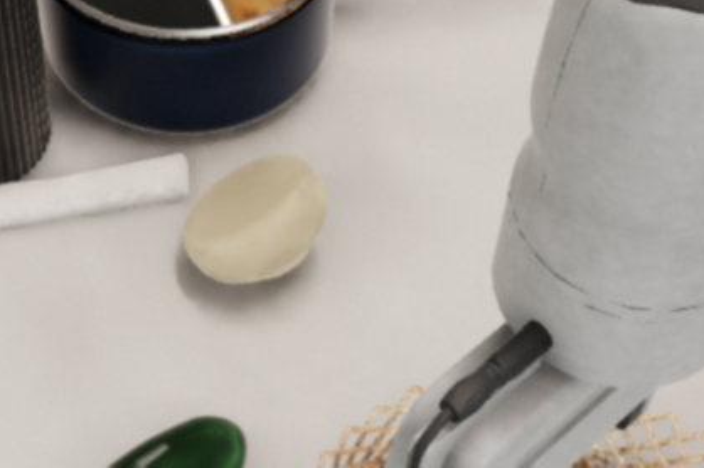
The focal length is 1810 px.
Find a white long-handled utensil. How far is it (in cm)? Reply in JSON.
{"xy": [152, 180], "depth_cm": 98.4}
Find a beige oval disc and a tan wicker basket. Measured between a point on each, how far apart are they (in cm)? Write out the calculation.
Beige oval disc: at (236, 226), depth ≈ 91.4 cm
Tan wicker basket: at (677, 440), depth ≈ 84.7 cm
Gap across the image ≈ 23.2 cm
Depth gap = 91.4 - 84.7 = 6.7 cm
Total distance = √(gap across the image² + depth gap²) = √(23.2² + 6.7²) = 24.1 cm
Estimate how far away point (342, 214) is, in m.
0.99
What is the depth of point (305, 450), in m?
0.89
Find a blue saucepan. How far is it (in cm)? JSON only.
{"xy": [221, 93], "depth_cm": 98.4}
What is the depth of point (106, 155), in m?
1.01
